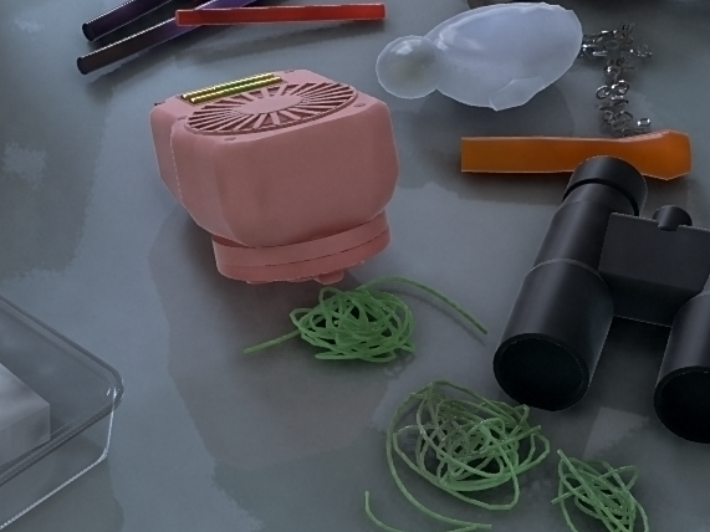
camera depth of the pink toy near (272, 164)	1.78 metres
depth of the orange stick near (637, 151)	1.89 metres
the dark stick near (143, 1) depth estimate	1.96 metres
